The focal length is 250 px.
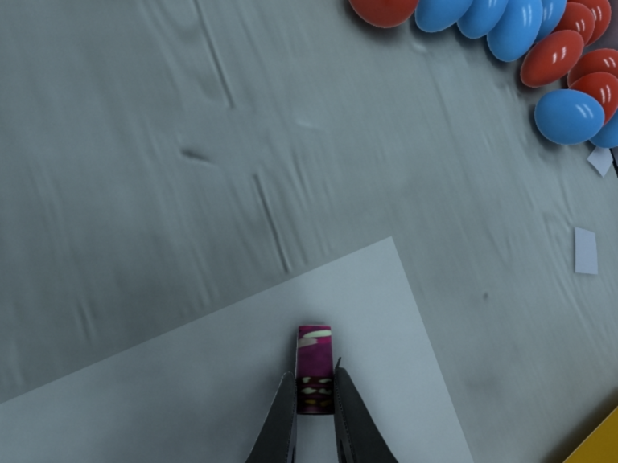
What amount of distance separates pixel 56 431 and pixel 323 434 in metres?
0.10

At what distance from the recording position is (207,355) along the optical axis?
0.318ft

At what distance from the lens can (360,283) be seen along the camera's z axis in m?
0.12

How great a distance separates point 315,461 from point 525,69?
0.26 m

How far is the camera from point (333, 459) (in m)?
0.10

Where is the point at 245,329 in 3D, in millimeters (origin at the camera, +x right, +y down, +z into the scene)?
(-27, 41, 102)

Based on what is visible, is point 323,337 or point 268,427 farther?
point 323,337

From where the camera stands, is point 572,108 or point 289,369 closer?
point 289,369

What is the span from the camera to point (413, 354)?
122mm

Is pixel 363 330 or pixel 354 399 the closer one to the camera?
pixel 354 399

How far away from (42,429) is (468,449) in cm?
17.9

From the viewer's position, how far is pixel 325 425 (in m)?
0.11

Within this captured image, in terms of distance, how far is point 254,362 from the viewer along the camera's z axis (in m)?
0.10

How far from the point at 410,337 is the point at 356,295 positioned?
0.118 feet

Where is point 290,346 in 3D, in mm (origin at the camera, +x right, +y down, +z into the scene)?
(-8, 50, 106)

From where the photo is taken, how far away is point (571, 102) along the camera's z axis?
15.3 centimetres

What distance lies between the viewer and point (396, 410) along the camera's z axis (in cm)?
11.6
